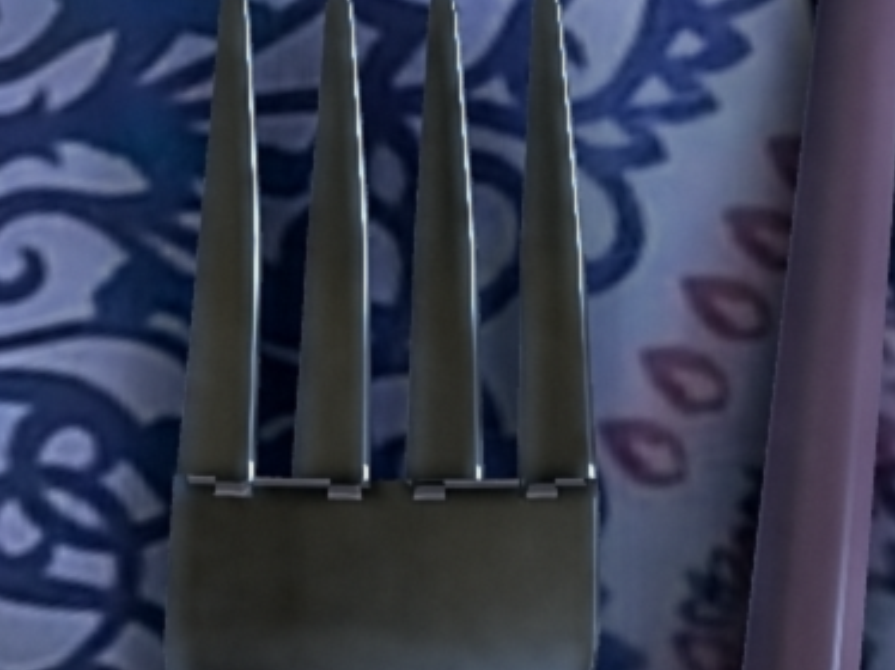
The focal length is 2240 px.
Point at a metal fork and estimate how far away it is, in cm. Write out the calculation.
Position in the image: (419, 640)
Edges: (170, 531), (598, 534)
Size in pixels = √((598 - 170)² + (534 - 531)²) = 428 px
True size ≈ 2.5 cm
Depth = focal length · true size / size in pixels = 2240 · 2.5 / 428 = 13.1 cm
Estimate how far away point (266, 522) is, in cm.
13.4
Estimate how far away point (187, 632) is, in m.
0.132
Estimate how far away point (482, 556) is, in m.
0.133
